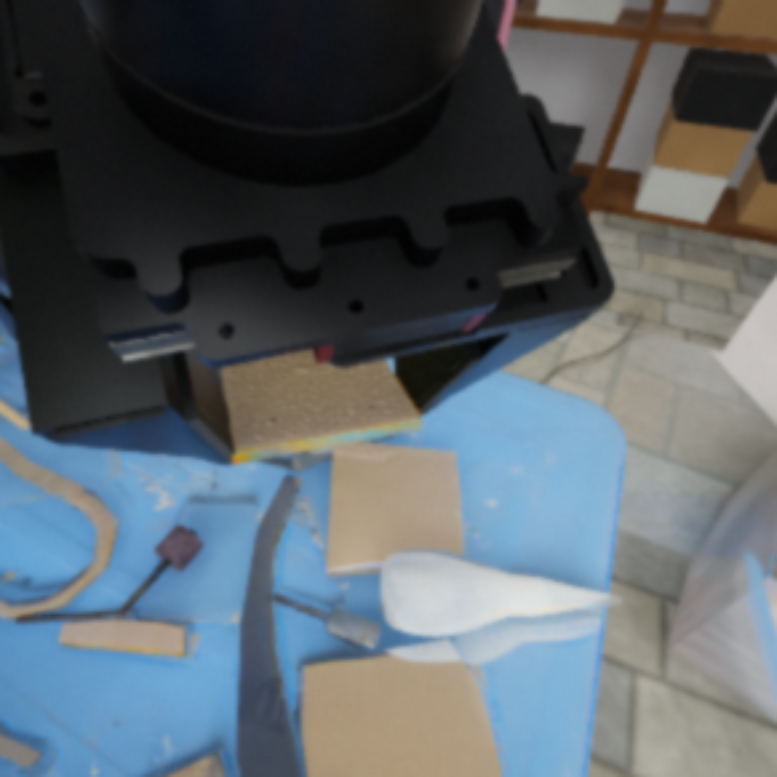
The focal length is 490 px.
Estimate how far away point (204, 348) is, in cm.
7.1
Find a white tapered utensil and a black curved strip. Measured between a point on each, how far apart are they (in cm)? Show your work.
White tapered utensil: pixel (431, 583), depth ~ 18.7 cm
Black curved strip: pixel (260, 663), depth ~ 18.4 cm
Offset in the image plane ~ 7.1 cm
Depth offset = 18.7 - 18.4 = 0.3 cm
Total distance = sqrt(offset in the image plane**2 + depth offset**2) = sqrt(7.1**2 + 0.3**2) = 7.1 cm
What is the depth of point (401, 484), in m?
0.237
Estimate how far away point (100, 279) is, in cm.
7.2
